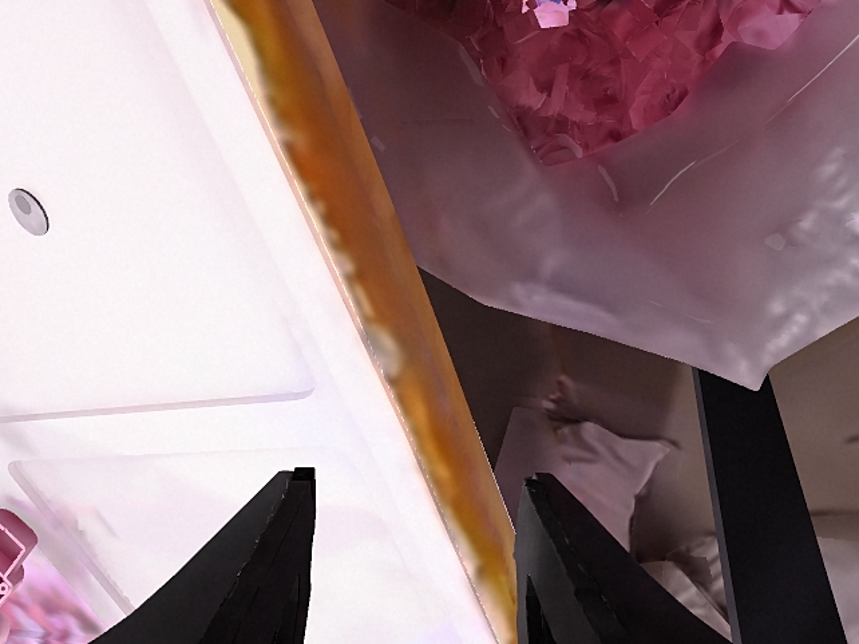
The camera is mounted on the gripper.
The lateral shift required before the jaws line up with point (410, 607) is 0.5 cm left.
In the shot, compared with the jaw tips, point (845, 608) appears lower.
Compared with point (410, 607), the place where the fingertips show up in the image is higher.
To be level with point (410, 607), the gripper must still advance 8.7 cm.
